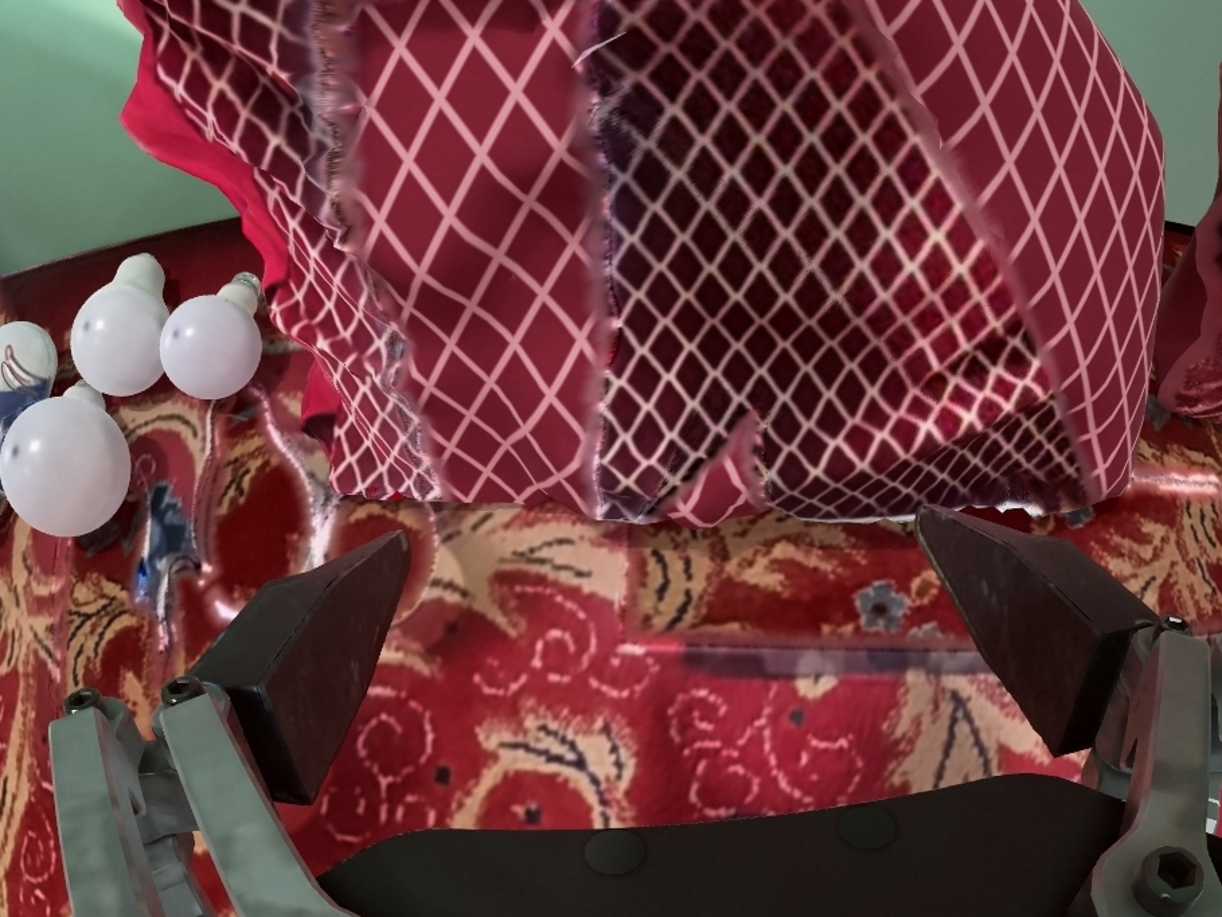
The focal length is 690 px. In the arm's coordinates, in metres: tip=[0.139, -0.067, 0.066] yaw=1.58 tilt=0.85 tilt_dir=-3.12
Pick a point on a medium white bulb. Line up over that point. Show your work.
Medium white bulb: at (123, 348)
Spot straight below the gripper: (656, 674)
Offset right in the picture ~ -0.296 m
Offset up in the picture ~ 0.168 m
Picture right, in the arm's axes = (cos(yaw), sin(yaw)) = (cos(1.58), sin(1.58)) = (-0.009, 1.000)
Picture up, in the arm's axes = (-sin(yaw), cos(yaw)) = (-1.000, -0.009)
Move = offset right * picture right + offset up * picture up = -0.296 * (-0.009, 1.000) + 0.168 * (-1.000, -0.009) = (-0.165, -0.298) m
Goal = tip + move = (0.139, -0.067) + (-0.165, -0.298) = (-0.026, -0.365) m
Length of the move = sqrt((-0.165)**2 + (-0.298)**2) = 0.341 m
Lined up before the move (within 0.02 m)? 0.341 >= 0.02, so no
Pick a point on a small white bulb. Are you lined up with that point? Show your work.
Small white bulb: at (198, 355)
Spot straight below the gripper: (656, 674)
Offset right in the picture ~ -0.233 m
Offset up in the picture ~ 0.153 m
Picture right, in the arm's axes = (cos(yaw), sin(yaw)) = (cos(1.58), sin(1.58)) = (-0.009, 1.000)
Picture up, in the arm's axes = (-sin(yaw), cos(yaw)) = (-1.000, -0.009)
Move = offset right * picture right + offset up * picture up = -0.233 * (-0.009, 1.000) + 0.153 * (-1.000, -0.009) = (-0.151, -0.234) m
Goal = tip + move = (0.139, -0.067) + (-0.151, -0.234) = (-0.012, -0.301) m
Length of the move = sqrt((-0.151)**2 + (-0.234)**2) = 0.278 m
Lined up (within 0.02 m)? 0.278 >= 0.02, so no
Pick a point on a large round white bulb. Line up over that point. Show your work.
Large round white bulb: at (81, 471)
Spot straight below the gripper: (656, 674)
Offset right in the picture ~ -0.287 m
Offset up in the picture ~ 0.083 m
Picture right, in the arm's axes = (cos(yaw), sin(yaw)) = (cos(1.58), sin(1.58)) = (-0.009, 1.000)
Picture up, in the arm's axes = (-sin(yaw), cos(yaw)) = (-1.000, -0.009)
Move = offset right * picture right + offset up * picture up = -0.287 * (-0.009, 1.000) + 0.083 * (-1.000, -0.009) = (-0.080, -0.288) m
Goal = tip + move = (0.139, -0.067) + (-0.080, -0.288) = (0.059, -0.355) m
Length of the move = sqrt((-0.080)**2 + (-0.288)**2) = 0.299 m
Lined up before the move (within 0.02 m)? 0.299 >= 0.02, so no
